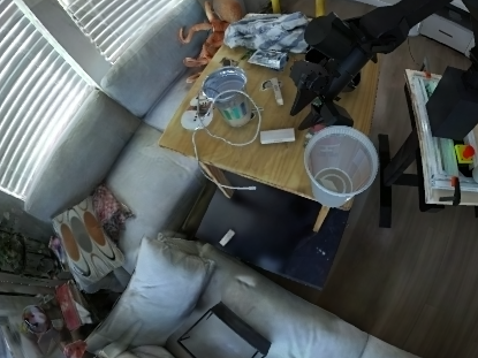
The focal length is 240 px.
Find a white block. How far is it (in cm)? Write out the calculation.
Location: (281, 135)
Opposite edges: (260, 137), (294, 134)
Apparent span = sqrt((294 - 260)^2 + (137 - 134)^2) = 34 px
Actual span: about 7.6 cm
Distance from the camera = focal length * actual span / apparent span = 240 * 7.6 / 34 = 53.6 cm
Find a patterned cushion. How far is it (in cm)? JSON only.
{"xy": [83, 258], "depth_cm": 88.0}
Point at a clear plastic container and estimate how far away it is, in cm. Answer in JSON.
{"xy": [339, 151], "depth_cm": 41.7}
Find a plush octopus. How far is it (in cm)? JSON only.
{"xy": [229, 5], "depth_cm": 125.0}
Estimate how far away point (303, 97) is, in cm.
47.2
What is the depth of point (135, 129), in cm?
131.7
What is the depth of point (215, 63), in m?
0.68
